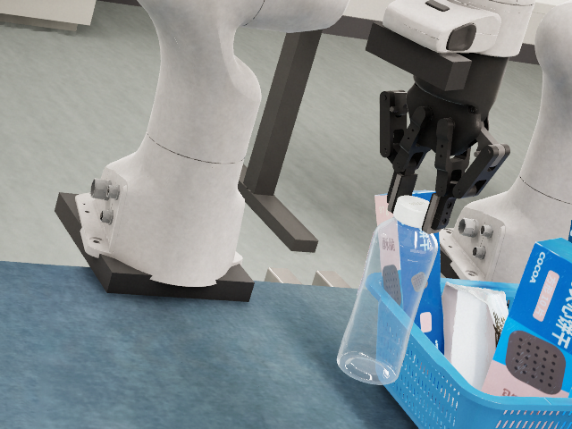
Q1. Estimate depth: the clear water bottle located at (391, 267).
A) 2.67 m
B) 1.41 m
A1. B)

Q2. Now determine: the surface at (510, 392) or the surface at (563, 184), which is farther from the camera?
A) the surface at (510, 392)
B) the surface at (563, 184)
A2. B)

Q3. How far is the surface at (223, 87) away from the clear water bottle located at (391, 267)?
A) 0.34 m
B) 0.53 m
A3. A)

Q4. What's the camera depth reading for the surface at (223, 87)?
A) 0.34 m
B) 1.65 m
C) 0.75 m
A4. B)

Q5. How much distance separates the camera from the surface at (164, 76)?
A) 1.68 m
B) 16.30 m
C) 7.64 m
D) 3.58 m
A5. A)

Q6. The surface at (120, 393) — depth?
A) 2.22 m
B) 1.51 m
A6. B)

